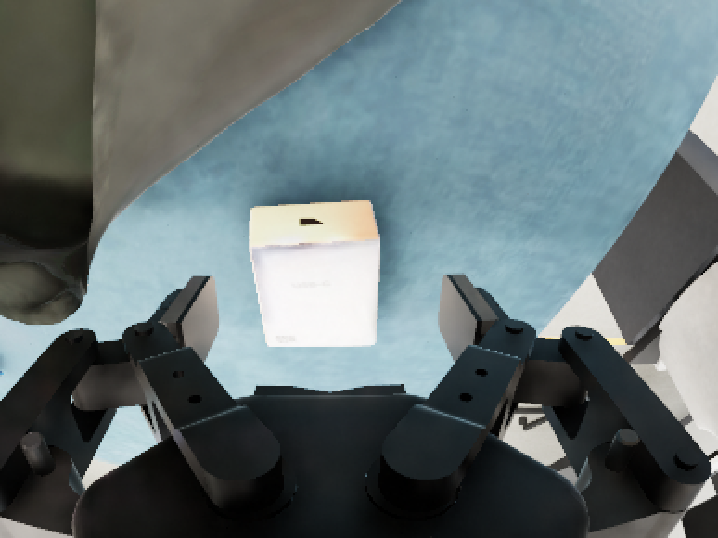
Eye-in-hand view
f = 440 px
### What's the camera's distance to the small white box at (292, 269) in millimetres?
about 180 mm

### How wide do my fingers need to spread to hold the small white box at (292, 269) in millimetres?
about 52 mm

